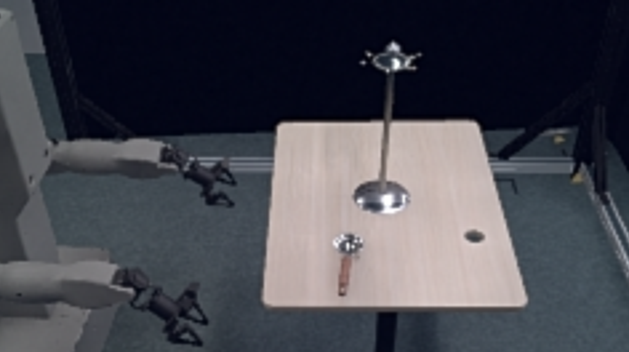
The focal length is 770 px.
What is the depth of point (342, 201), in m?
2.04
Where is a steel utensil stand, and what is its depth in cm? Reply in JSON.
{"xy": [379, 193], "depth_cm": 203.0}
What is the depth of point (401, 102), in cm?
325.8
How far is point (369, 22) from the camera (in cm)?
303.0
